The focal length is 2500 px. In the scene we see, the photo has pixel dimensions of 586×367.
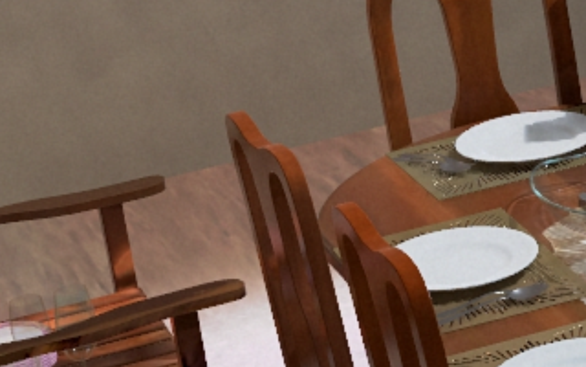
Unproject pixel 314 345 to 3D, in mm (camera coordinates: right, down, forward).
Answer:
(33, 254, 3916)

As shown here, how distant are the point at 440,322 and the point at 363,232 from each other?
1.491 ft

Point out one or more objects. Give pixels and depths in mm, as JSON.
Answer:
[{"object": "wooden chair", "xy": [484, 85], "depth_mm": 4719}]

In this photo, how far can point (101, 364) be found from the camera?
4.948 metres

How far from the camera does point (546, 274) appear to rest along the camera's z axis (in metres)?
3.936

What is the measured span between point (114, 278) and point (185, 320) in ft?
2.276

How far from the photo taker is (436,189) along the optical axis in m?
4.380

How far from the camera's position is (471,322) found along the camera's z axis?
3.803m

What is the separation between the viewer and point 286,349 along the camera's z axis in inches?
162.68

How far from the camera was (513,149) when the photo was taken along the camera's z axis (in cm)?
450.4

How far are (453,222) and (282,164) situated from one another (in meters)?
0.579

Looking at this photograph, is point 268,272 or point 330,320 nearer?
point 330,320

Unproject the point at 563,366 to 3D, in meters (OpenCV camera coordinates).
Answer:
(0.387, 0.261, 3.583)

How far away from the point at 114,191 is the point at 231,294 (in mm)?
718

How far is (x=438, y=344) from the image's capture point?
323.2 centimetres

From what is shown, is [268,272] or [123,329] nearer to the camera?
[268,272]

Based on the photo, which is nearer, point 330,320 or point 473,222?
point 330,320

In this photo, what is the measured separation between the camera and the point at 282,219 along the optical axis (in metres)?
3.864
